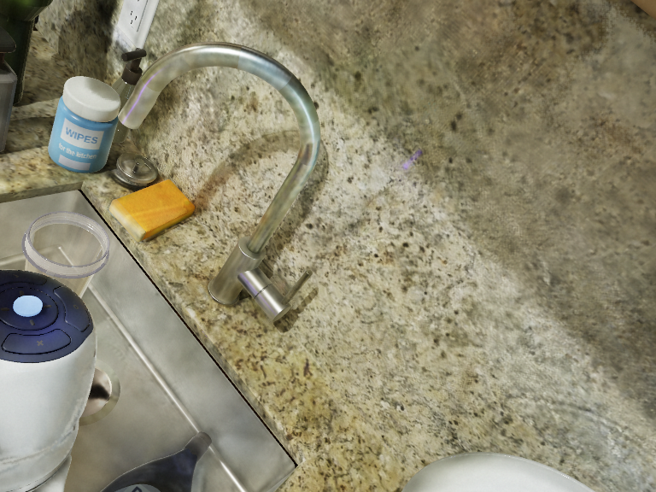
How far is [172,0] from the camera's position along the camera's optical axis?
0.703 metres

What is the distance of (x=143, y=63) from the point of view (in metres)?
0.774

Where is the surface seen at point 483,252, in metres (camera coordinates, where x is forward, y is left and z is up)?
(0.539, -0.176, -0.007)

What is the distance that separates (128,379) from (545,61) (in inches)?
27.13

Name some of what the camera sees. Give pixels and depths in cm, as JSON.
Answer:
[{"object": "orange sponge", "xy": [160, 215], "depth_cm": 73.1}, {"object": "blue container", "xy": [84, 154], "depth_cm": 70.9}, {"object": "tap spout", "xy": [312, 137], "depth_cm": 54.2}]

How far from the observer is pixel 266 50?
2.078ft

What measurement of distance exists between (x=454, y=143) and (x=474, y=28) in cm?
11.6

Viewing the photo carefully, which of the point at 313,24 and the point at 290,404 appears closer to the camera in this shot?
the point at 313,24

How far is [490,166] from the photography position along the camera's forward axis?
0.509 metres

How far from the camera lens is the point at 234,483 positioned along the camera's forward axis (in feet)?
2.326

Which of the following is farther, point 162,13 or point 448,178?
point 162,13

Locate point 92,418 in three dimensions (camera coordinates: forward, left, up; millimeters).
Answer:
(670, 323, -237)

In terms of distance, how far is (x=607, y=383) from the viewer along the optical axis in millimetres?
500

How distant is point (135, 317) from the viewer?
747 mm

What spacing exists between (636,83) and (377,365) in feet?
1.470

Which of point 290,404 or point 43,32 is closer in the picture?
point 290,404

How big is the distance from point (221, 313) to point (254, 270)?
87mm

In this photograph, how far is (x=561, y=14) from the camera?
436 millimetres
